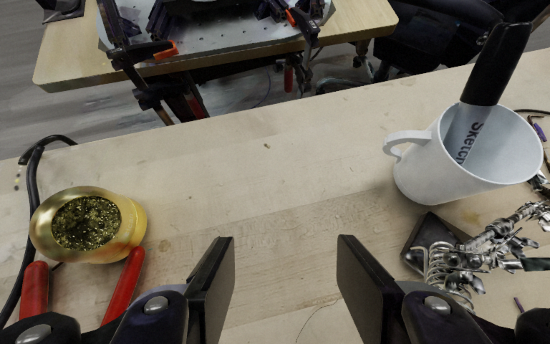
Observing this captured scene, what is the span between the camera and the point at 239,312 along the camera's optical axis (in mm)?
201

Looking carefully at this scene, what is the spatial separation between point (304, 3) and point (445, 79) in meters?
0.278

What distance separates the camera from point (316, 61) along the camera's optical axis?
57.86 inches

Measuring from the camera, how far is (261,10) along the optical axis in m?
0.407

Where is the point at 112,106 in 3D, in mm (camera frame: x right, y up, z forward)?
(-1028, 414, 1388)

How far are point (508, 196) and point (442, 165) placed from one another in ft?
0.444

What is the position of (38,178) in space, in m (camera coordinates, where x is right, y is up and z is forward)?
(-0.278, -0.007, 0.259)

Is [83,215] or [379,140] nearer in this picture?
[83,215]

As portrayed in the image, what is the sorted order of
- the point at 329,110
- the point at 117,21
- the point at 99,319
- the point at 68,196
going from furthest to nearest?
the point at 117,21 > the point at 329,110 > the point at 99,319 > the point at 68,196

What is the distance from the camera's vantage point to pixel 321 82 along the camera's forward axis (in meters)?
1.266

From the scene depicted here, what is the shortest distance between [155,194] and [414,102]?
333 mm

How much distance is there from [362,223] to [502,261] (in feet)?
0.392

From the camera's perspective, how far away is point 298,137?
26.7cm

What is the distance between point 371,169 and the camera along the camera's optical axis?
248 millimetres

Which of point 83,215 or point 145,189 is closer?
point 83,215

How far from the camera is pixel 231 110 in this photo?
1.345 meters

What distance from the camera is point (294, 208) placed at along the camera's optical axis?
23.5cm
